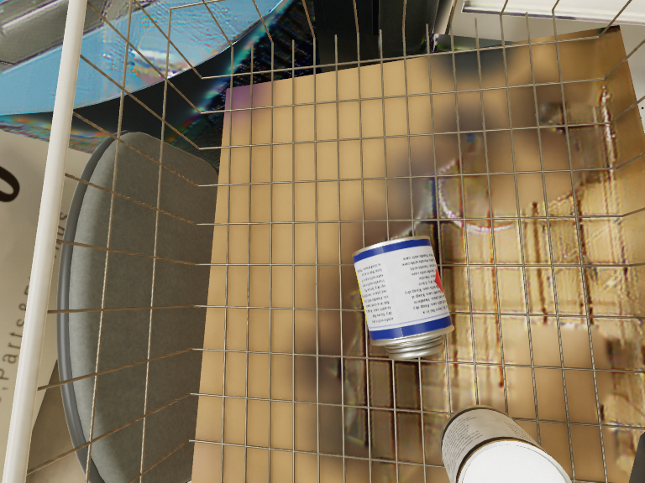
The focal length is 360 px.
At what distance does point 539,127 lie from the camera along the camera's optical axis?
0.334 meters

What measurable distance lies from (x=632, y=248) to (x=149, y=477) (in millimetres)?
500

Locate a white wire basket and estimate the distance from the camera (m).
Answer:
(17, 435), 0.203 m

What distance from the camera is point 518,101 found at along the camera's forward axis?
0.344 meters

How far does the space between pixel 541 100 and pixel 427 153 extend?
116mm

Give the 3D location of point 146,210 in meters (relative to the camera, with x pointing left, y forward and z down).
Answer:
(0.209, 0.429, -0.036)

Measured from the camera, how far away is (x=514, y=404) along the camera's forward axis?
11.98 inches

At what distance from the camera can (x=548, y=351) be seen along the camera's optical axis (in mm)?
306

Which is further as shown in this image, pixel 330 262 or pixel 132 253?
pixel 330 262

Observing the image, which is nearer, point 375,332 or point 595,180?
point 375,332

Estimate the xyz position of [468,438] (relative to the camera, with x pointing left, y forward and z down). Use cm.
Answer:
(-9.9, 24.4, 13.3)

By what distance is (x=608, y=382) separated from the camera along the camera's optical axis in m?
0.295

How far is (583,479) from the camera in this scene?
0.943 feet

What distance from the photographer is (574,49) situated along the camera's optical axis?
342 mm

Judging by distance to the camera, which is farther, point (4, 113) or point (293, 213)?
point (4, 113)

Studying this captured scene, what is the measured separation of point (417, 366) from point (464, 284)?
8.5 cm

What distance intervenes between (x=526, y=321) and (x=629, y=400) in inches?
3.72

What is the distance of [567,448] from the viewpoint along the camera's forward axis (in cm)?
29.3
